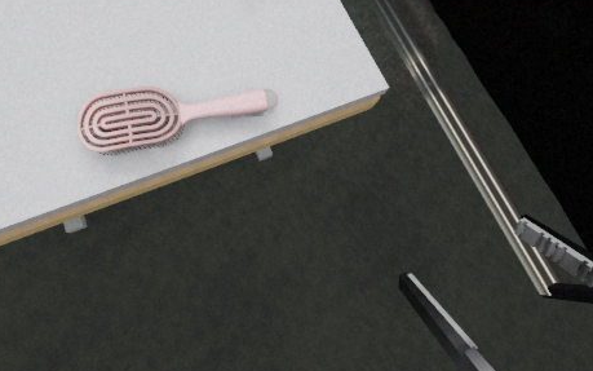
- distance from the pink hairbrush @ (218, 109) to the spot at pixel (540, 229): 32 cm
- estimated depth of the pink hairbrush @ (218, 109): 38 cm
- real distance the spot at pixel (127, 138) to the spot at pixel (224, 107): 12 cm
